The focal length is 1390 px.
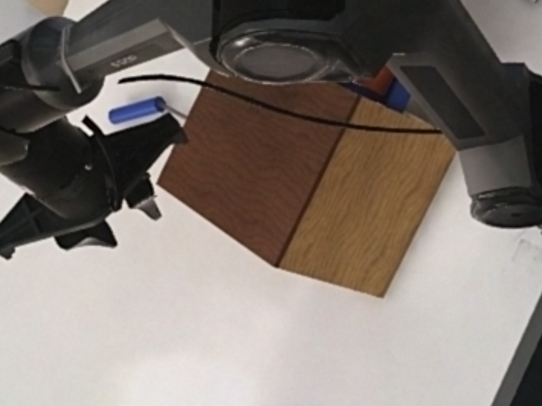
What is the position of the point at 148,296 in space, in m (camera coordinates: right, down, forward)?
(-0.122, 0.094, 1.386)

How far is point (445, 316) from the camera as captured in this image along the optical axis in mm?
1136

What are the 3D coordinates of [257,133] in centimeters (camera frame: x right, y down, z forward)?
(-1.1, -5.7, 113.0)

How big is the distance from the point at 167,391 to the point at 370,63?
68.0 cm

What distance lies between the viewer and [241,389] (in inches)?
50.05

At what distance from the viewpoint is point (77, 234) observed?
1024 millimetres

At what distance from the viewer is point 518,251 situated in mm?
1102

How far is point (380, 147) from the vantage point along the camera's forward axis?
43.50 inches

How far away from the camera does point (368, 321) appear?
118.9cm

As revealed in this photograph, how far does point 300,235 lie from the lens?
108.8 cm

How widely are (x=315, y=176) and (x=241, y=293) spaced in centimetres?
25.5

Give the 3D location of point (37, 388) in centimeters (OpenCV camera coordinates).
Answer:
(-24.8, 19.7, 147.3)

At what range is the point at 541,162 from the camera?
91.7 centimetres

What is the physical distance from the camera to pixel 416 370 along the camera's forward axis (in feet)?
3.75

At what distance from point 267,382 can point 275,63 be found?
586mm
